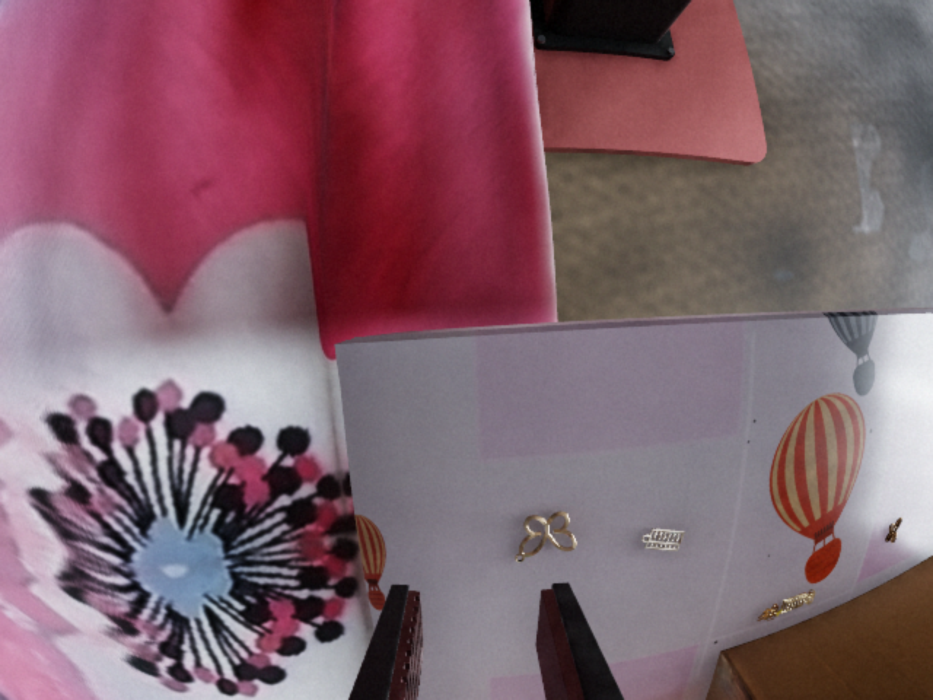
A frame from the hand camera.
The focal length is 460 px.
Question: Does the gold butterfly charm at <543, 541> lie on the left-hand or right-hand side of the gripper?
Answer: Right.

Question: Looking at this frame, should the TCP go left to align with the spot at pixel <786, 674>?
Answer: Nope.

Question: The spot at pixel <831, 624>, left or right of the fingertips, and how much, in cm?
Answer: 18.0 cm to the right.

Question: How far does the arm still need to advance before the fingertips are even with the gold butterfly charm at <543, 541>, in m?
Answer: 0.044 m.

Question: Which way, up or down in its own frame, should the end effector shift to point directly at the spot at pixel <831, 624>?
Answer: Down.

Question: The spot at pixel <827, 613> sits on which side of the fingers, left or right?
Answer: Right.

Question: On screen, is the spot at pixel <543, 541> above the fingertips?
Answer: Yep.

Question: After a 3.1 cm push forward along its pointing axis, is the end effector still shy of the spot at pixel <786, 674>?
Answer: Nope.

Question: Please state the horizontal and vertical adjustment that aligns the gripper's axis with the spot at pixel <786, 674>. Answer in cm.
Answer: 13.8 cm to the right and 7.3 cm down.

